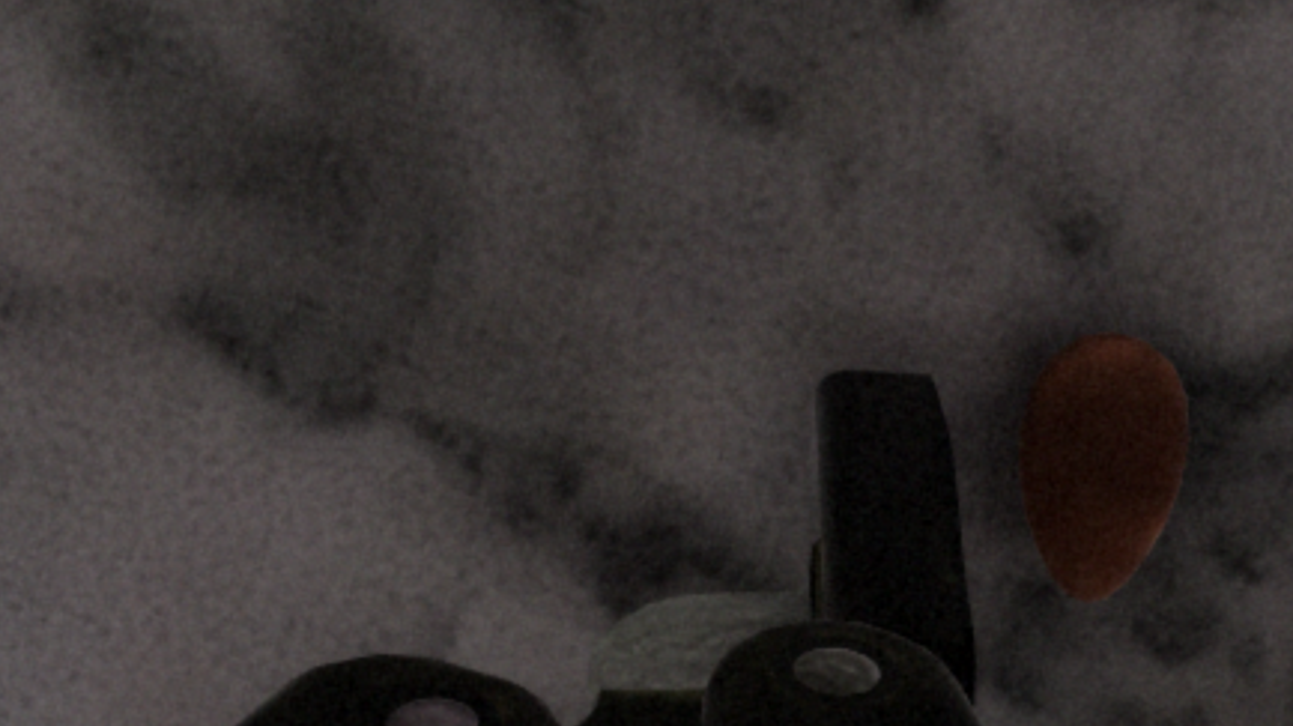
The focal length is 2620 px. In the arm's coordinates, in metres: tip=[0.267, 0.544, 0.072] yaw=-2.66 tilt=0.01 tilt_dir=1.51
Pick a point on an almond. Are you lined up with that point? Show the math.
Almond: pixel (1082, 497)
Spot straight below the gripper: (1149, 478)
Gap right in the picture ~ -0.004 m
Gap up in the picture ~ -0.001 m
Picture right, in the arm's axes = (cos(yaw), sin(yaw)) = (cos(-2.66), sin(-2.66)) = (-0.886, -0.463)
Picture up, in the arm's axes = (-sin(yaw), cos(yaw)) = (0.463, -0.886)
Move = gap right * picture right + gap up * picture up = -0.004 * (-0.886, -0.463) + (-0.001) * (0.463, -0.886) = (0.003, 0.003) m
New position = tip + move = (0.267, 0.544) + (0.003, 0.003) = (0.270, 0.547) m
Distance to move = sqrt(0.003**2 + 0.003**2) = 0.004 m
Lined up (within 0.02 m)? 0.004 < 0.02, so yes
